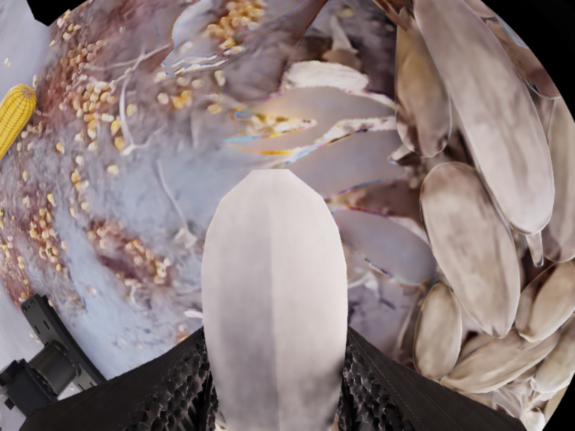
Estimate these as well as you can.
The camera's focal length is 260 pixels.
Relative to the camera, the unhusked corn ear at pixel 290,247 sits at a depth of 0.05 m.
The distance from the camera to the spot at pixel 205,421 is 0.06 m.
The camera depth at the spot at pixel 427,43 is 0.14 m.
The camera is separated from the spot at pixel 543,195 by 0.13 m.
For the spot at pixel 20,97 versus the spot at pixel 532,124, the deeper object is the spot at pixel 20,97.
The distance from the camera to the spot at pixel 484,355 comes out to 0.19 m.
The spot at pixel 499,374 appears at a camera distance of 0.17 m.
